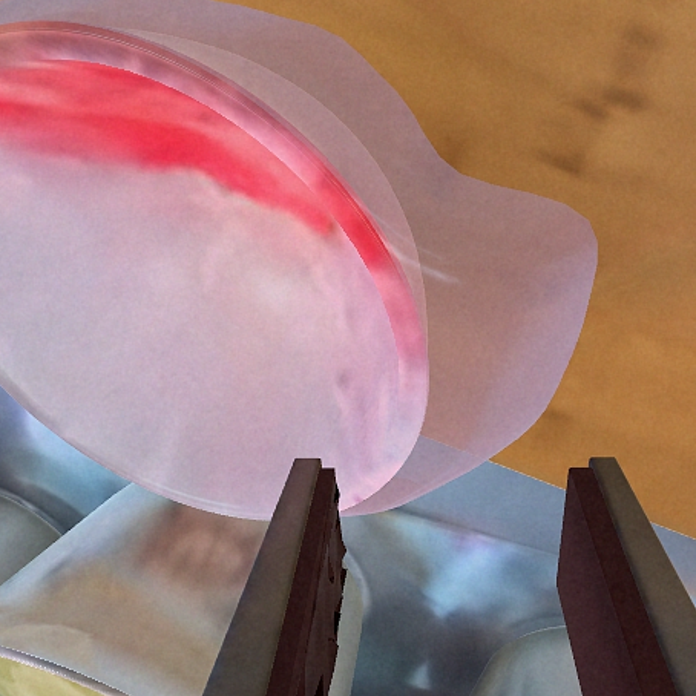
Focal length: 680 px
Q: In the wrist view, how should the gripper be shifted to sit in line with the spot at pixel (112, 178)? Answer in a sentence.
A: The sideways and vertical offset from the gripper's axis to the spot at pixel (112, 178) is 3.6 inches to the left and 1.0 inches up.
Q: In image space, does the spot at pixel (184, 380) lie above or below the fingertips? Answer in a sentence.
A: The spot at pixel (184, 380) appears above the fingertips in the picture.
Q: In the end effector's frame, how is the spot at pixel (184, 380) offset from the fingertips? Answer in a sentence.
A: Shift 3.1 inches to the left, 1.5 inches down and 4.4 inches forward.
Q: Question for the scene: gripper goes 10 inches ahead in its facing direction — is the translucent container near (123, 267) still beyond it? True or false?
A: false
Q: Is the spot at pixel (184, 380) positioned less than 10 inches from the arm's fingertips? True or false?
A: true
